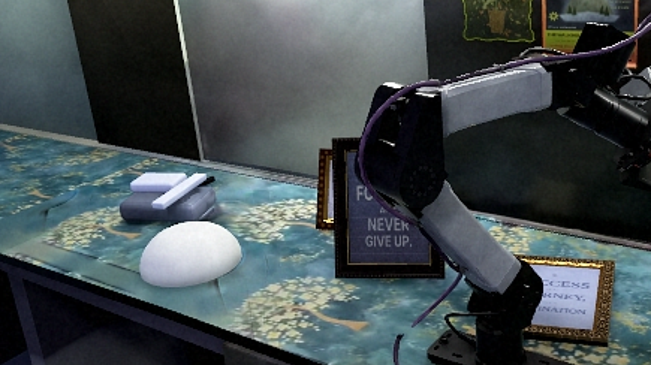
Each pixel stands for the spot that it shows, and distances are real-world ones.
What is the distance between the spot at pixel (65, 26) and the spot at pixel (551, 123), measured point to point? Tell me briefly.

approx 4.8 feet

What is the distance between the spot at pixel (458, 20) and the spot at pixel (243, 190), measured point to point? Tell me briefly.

approx 2.2 feet

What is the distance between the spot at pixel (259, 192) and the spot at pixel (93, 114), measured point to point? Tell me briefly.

approx 2.4 feet

